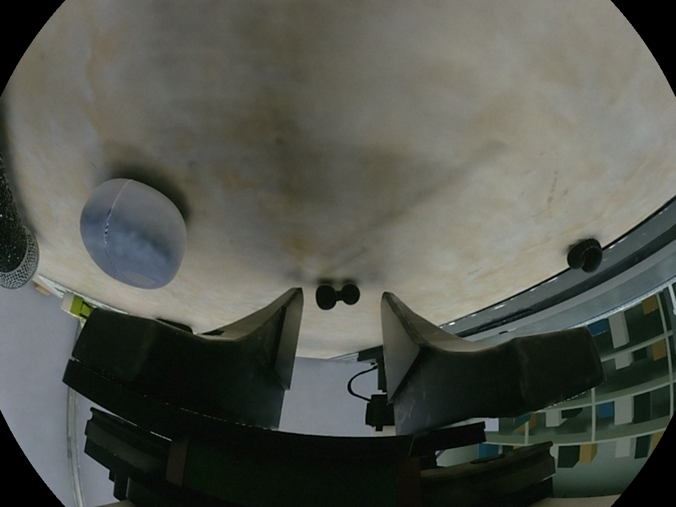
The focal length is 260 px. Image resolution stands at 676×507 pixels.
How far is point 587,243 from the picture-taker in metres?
0.097

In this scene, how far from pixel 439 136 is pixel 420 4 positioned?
0.036 meters

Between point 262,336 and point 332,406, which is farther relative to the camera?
point 332,406

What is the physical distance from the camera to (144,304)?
0.242 meters

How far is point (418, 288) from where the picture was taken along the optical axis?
0.160m

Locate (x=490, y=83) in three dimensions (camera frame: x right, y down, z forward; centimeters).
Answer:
(3.6, -4.0, 4.4)

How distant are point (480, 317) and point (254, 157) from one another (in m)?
0.264

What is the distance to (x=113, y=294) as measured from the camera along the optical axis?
22.1cm

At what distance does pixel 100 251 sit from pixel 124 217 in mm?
20

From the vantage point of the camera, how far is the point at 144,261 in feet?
0.230

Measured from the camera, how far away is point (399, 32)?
0.037 meters

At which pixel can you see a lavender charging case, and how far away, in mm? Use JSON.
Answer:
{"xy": [115, 239], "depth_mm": 60}

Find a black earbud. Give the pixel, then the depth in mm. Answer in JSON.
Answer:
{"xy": [348, 297], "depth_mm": 144}

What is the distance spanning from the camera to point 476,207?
8.6 cm

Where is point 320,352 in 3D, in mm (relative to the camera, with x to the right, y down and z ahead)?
(-35, 198, 489)

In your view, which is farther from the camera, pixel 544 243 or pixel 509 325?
pixel 509 325

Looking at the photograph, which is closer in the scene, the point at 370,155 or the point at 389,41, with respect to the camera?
the point at 389,41

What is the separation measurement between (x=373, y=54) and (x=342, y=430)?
2.580 ft

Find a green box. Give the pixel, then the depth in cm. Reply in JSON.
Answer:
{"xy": [82, 312], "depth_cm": 26.8}

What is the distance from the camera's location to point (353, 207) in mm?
90
